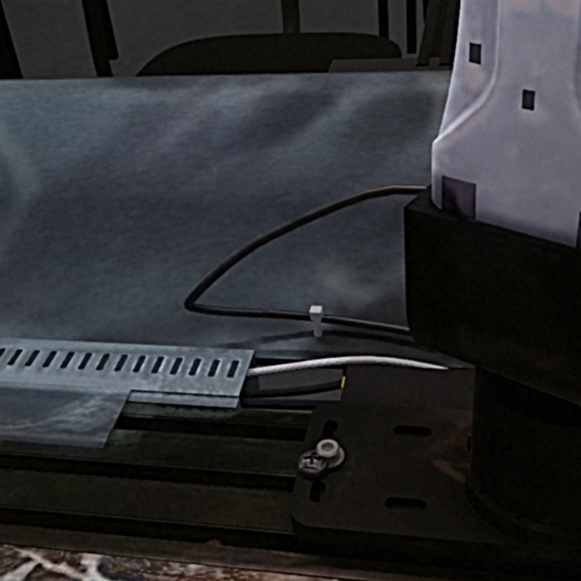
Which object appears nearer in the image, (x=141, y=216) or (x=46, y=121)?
(x=141, y=216)

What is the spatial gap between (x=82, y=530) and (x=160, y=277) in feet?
0.591

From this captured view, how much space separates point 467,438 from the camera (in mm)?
353

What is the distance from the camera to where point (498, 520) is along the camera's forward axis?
1.046 feet

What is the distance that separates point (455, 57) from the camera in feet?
0.723

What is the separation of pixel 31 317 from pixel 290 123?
0.856ft

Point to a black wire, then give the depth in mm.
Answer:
[333, 206], 405 mm

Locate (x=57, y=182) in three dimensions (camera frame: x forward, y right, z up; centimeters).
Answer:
(62.2, -16.7, 7.8)

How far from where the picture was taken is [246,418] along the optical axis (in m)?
0.409

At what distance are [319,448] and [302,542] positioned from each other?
4.0 cm

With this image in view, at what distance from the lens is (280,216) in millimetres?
555

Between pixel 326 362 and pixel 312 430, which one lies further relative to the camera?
pixel 326 362

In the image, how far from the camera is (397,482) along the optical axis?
0.345m

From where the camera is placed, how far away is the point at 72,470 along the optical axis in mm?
403

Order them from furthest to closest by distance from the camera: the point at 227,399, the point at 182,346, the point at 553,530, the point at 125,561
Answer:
1. the point at 182,346
2. the point at 227,399
3. the point at 125,561
4. the point at 553,530

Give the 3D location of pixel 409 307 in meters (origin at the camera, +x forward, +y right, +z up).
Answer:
(0.266, 0.036, -0.005)

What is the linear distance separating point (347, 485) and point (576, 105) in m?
0.193

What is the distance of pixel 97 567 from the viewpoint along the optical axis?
1.138 feet
